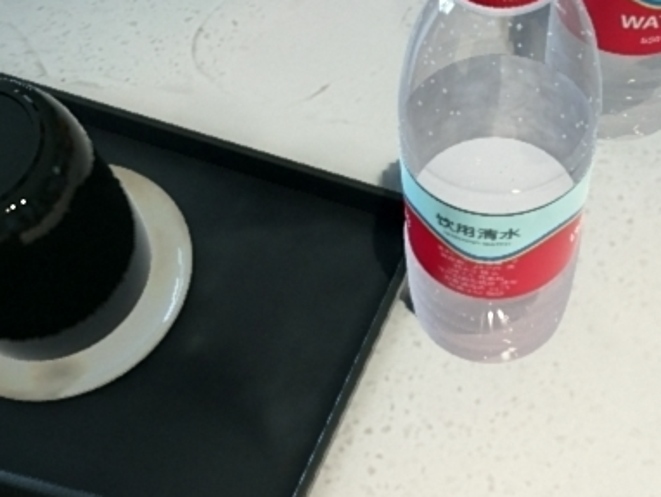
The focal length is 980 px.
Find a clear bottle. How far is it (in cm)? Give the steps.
Position in the image: (514, 175)
Edges: (399, 159), (593, 164)
Size in pixels = sqrt((593 - 399)^2 + (164 - 159)^2) = 194 px
Real size: about 5.8 cm
Depth = focal length * real size / size in pixels = 980 * 5.8 / 194 = 29.3 cm
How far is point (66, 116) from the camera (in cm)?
35.9
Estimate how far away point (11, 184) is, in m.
0.336
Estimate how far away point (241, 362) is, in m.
0.405
